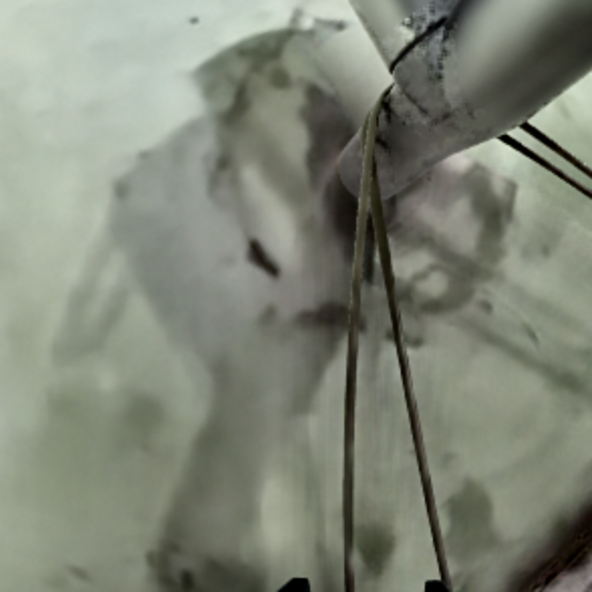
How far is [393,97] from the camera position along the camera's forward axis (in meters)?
0.080

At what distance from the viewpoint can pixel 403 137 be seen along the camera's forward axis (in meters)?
0.083

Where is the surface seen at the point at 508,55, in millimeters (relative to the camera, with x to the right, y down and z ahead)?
(23, -26, 50)

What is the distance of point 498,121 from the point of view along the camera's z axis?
6.3 cm

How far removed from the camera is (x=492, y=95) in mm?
57

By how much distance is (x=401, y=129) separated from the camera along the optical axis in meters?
0.081

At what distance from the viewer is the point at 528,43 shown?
0.046 metres

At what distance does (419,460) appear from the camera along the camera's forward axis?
0.087 meters

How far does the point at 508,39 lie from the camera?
48mm

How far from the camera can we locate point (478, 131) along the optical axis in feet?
0.220
